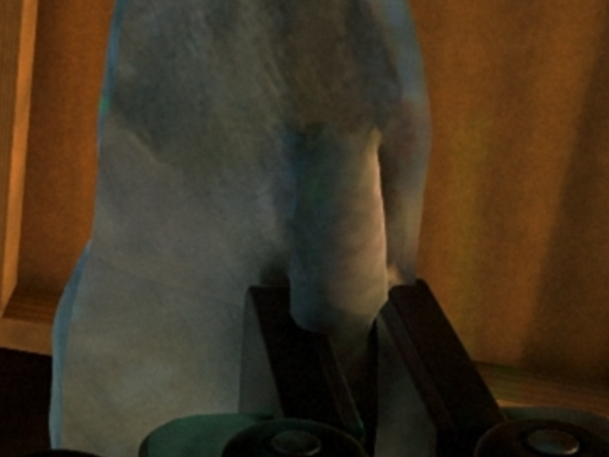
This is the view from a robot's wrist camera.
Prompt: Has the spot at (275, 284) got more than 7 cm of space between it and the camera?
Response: Yes.

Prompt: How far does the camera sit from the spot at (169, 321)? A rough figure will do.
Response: 18 cm.

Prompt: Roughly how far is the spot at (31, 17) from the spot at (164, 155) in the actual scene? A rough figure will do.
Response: 19 cm.

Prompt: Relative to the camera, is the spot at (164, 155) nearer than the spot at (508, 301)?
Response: Yes.

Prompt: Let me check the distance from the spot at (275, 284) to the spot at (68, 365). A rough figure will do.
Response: 3 cm.

